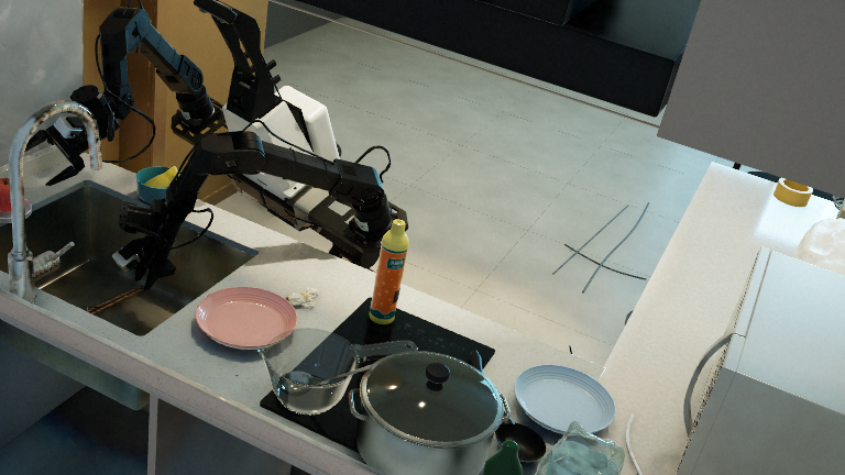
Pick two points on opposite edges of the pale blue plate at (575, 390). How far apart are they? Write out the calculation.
Physical span ≈ 19.8 cm
Opposite edges: (515, 384), (614, 417)
Span in pixels = √((614 − 515)² + (417 − 384)²) = 104 px
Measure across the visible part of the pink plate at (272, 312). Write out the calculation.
Physical span ≈ 19.7 cm
Opposite edges: (195, 318), (296, 318)
Span in pixels = 296 − 195 = 101 px
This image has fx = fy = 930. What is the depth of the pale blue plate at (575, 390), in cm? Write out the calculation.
Distance from the camera = focal length × physical span / span in pixels = 930 × 19.8 / 104 = 177.1 cm
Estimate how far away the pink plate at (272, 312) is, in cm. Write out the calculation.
Distance from the camera = focal length × physical span / span in pixels = 930 × 19.7 / 101 = 181.4 cm
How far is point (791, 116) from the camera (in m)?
1.006
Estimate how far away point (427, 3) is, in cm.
113.6
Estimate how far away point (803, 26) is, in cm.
96.5
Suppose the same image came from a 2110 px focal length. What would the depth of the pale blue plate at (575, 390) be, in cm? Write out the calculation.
Distance from the camera = focal length × physical span / span in pixels = 2110 × 19.8 / 104 = 401.7 cm
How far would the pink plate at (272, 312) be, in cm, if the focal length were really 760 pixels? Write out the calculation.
Distance from the camera = focal length × physical span / span in pixels = 760 × 19.7 / 101 = 148.2 cm
